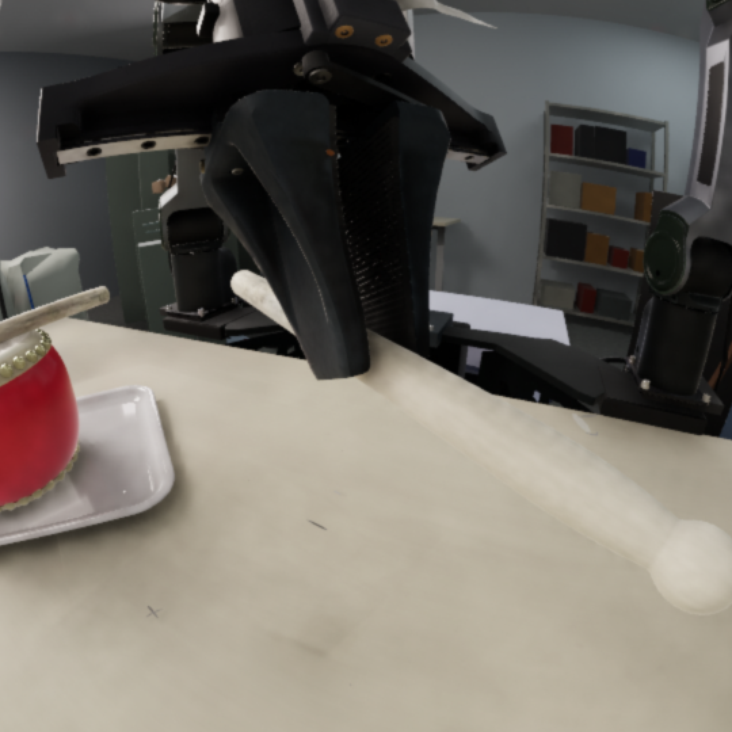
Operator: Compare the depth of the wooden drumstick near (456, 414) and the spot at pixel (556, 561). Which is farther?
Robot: The spot at pixel (556, 561).
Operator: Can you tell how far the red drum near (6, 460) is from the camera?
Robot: 7.0 inches.
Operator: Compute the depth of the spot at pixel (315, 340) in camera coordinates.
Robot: 4.3 inches.
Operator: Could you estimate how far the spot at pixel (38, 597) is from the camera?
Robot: 5.8 inches.
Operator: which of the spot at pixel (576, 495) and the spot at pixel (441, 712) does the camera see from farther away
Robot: The spot at pixel (441, 712).
